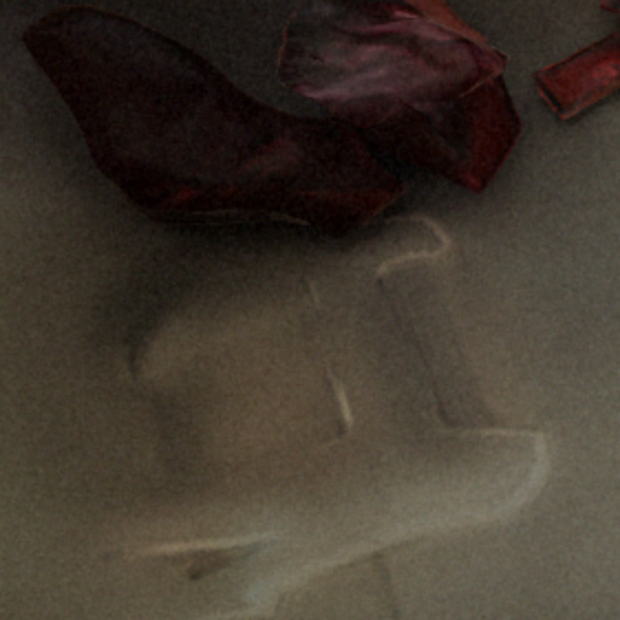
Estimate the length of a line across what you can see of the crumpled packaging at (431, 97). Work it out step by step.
Real size ~ 21.6 cm
Edges: (287, 20), (516, 142)
Size in the image = sqrt((516 - 287)**2 + (142 - 20)**2) = 259 px
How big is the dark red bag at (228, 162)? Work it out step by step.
Real size ~ 31.4 cm
Edges: (35, 65), (357, 228)
Size in the image = sqrt((357 - 35)**2 + (228 - 65)**2) = 361 px
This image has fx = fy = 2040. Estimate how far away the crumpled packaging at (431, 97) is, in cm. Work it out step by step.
Depth = focal length * real size / size in the image = 2040 * 21.6 / 259 = 170.1 cm
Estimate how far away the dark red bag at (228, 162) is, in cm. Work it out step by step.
Depth = focal length * real size / size in the image = 2040 * 31.4 / 361 = 177.4 cm
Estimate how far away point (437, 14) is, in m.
1.777
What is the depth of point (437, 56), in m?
1.613
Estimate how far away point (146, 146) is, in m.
1.659
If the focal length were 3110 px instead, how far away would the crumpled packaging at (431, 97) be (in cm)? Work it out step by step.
Depth = focal length * real size / size in the image = 3110 * 21.6 / 259 = 259.4 cm
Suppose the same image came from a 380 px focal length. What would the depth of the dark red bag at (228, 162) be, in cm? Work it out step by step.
Depth = focal length * real size / size in the image = 380 * 31.4 / 361 = 33.1 cm
